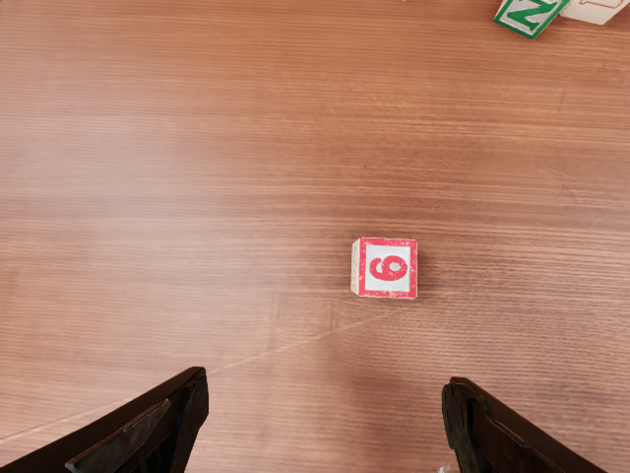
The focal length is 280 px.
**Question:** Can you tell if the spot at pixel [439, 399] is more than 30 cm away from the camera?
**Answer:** no

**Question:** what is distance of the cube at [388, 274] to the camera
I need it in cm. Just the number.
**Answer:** 14.2

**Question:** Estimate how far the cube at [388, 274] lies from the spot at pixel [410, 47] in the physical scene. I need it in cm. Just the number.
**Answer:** 15.4

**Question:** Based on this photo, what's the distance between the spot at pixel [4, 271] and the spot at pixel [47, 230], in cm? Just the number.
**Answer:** 3.5

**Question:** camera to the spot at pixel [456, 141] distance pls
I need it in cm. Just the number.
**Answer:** 18.1

